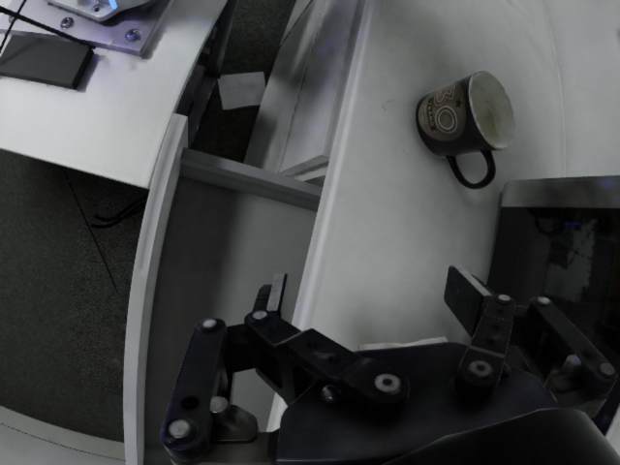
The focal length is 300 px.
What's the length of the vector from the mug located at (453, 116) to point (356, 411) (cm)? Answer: 30.0 centimetres
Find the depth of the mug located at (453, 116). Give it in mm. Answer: 275 millimetres
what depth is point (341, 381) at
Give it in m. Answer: 0.068 metres
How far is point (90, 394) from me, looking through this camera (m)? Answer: 0.917 metres
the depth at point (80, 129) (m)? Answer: 0.312 metres
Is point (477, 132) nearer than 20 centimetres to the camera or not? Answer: No
